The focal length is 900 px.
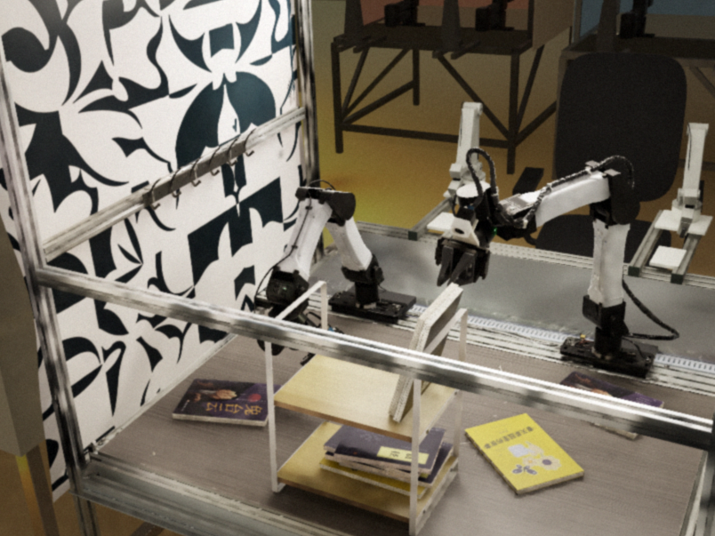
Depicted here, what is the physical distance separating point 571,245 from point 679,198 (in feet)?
2.48

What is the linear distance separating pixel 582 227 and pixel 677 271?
3.559 ft

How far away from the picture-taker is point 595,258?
1958 millimetres

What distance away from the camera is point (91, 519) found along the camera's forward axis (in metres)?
1.92

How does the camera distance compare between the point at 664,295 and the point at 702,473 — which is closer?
the point at 702,473

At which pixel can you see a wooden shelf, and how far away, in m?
(317, 385), 1.648 m

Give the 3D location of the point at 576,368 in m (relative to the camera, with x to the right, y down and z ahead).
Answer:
(0.502, 0.230, 2.067)

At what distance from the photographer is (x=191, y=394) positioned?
199.5 centimetres

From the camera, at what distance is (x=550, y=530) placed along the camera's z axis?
158.3 centimetres

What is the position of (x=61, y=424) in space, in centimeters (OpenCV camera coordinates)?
(-60.3, 31.9, 181.1)

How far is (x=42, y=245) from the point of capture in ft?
5.43

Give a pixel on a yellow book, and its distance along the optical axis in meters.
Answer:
(541, 467), 1.725 meters

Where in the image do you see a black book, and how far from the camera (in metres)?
(437, 319), 1.449 metres

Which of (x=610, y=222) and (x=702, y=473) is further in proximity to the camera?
(x=610, y=222)

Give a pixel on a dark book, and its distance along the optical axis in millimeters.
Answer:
(253,400), 1964 millimeters

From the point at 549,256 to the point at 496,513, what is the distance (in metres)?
1.14

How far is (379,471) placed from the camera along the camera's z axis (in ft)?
5.40

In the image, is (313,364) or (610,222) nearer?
(313,364)

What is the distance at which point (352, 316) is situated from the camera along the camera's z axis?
232.3 centimetres

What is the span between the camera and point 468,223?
5.380 feet

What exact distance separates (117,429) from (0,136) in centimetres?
69.6
